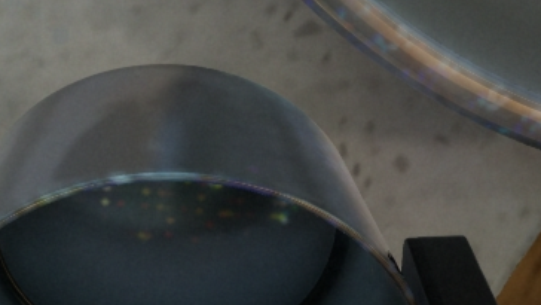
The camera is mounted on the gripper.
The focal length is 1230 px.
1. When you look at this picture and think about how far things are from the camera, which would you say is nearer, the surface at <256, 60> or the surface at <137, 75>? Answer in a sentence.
The closer one is the surface at <137, 75>.
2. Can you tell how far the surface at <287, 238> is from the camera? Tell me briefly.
15.8cm from the camera.
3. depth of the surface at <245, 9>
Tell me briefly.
Around 25.3cm.
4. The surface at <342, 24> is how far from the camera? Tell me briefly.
Looks like 17.7cm.
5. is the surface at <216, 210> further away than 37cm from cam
no
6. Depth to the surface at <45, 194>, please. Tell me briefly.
11.6cm, roughly.
